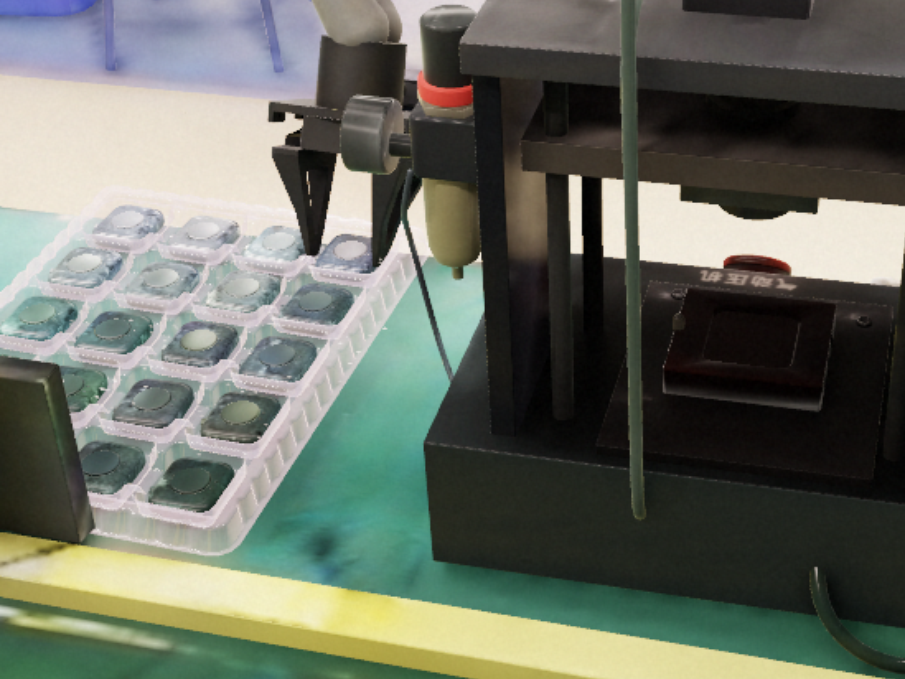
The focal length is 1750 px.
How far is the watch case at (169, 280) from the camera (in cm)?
111.4
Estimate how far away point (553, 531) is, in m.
0.89
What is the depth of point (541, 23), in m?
0.75
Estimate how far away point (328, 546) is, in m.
0.94
